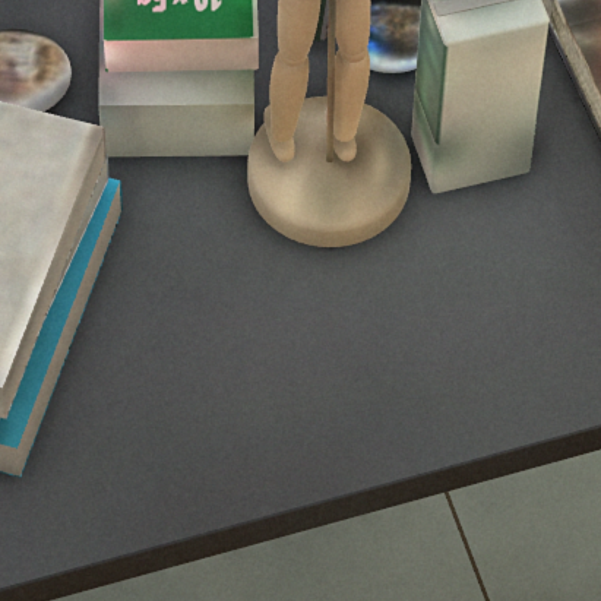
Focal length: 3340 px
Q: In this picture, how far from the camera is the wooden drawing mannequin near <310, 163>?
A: approx. 1.69 m
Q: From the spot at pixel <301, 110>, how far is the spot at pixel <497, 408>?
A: approx. 0.19 m
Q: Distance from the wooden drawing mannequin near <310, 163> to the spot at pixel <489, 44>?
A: approx. 0.13 m
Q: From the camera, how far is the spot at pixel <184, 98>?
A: approx. 1.68 m
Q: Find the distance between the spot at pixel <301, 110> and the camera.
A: approx. 1.71 m
